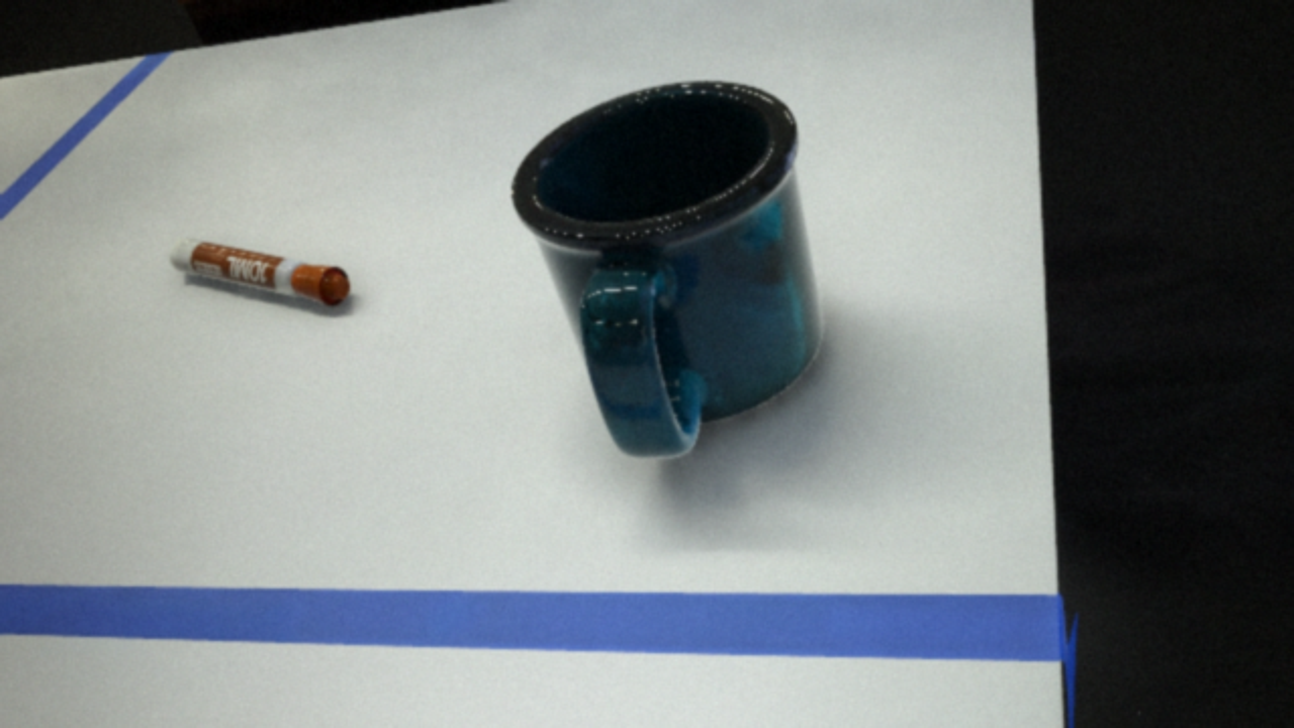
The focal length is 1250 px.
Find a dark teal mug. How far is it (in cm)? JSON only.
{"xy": [702, 274], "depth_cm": 42.2}
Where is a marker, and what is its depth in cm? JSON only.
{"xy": [205, 257], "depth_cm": 63.1}
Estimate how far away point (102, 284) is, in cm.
67.1
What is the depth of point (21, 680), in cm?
45.3
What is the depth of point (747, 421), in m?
0.464
